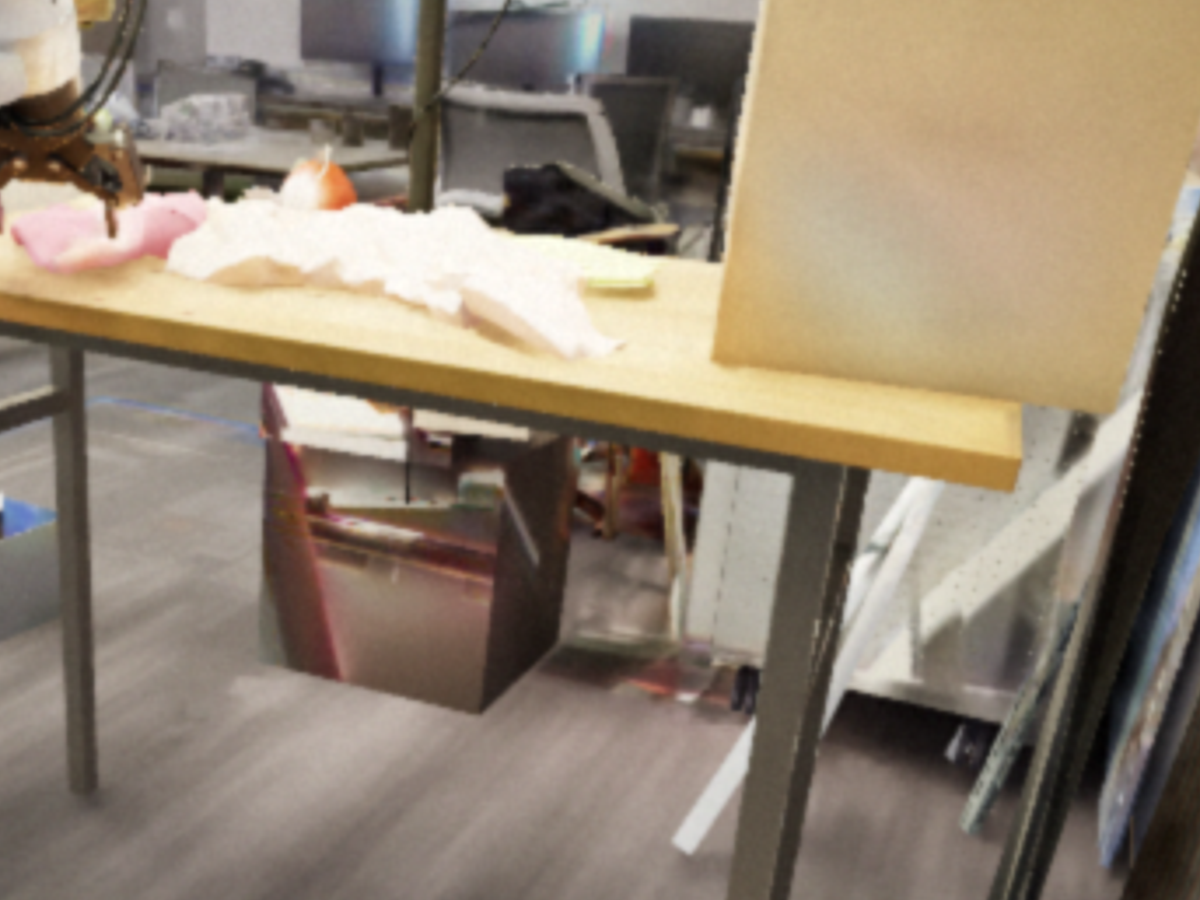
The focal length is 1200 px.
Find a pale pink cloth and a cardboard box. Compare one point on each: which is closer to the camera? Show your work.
Pale pink cloth: pixel (260, 246), depth ≈ 97.0 cm
Cardboard box: pixel (981, 173), depth ≈ 74.3 cm
Depths: 74.3 < 97.0
Closer to the camera: cardboard box
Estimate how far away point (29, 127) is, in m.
0.86
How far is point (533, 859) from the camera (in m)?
1.77
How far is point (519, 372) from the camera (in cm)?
77.9
